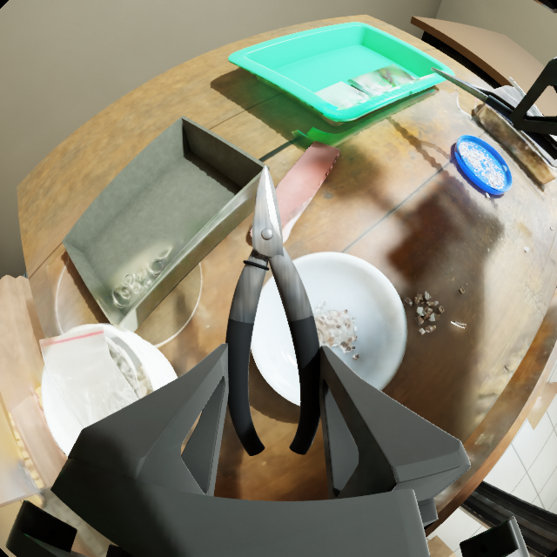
- How much further from the lens than the point at (255, 172) is the brown block at (505, 132)? In cm, please. A rough figure will do. Write numbers in words.
- three centimetres
- does the point at (384, 175) sit further than 30 centimetres away from the lens
Yes or no?
- no
- For the pink slab at (299, 188) and the black handled pliers at (301, 339), which is farther from the camera?
- the pink slab
- Looking at this photo, what's the depth of the metal tray at (189, 185)? In cm, please. A rough figure will do. Write numbers in words.
- twenty-two centimetres
- Can you tell if the long nose pliers at (466, 85) is more than 10 centimetres away from the camera? Yes or no?
- yes
- How far is the point at (298, 78) from where the picture was taken? In cm, please. A rough figure will do. Write numbers in words.
- twenty-seven centimetres
